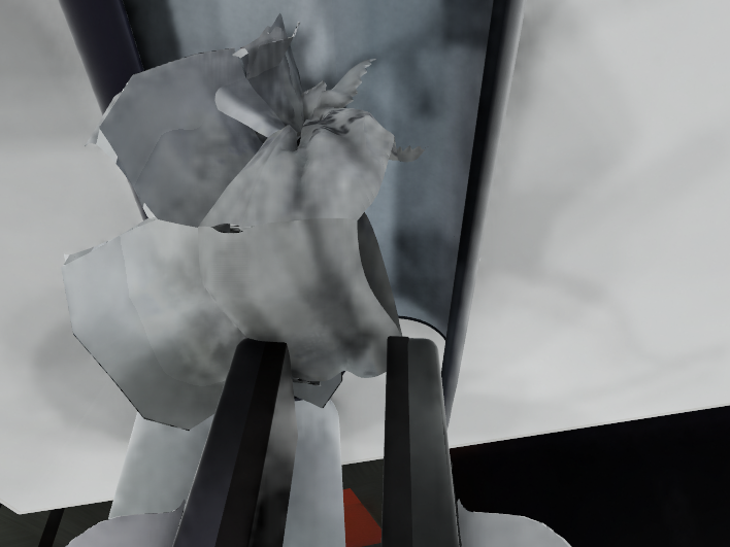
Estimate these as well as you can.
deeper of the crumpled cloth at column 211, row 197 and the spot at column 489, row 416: spot at column 489, row 416
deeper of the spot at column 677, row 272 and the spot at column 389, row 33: spot at column 677, row 272
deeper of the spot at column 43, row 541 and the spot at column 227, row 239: spot at column 43, row 541
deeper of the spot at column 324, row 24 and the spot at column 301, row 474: spot at column 301, row 474
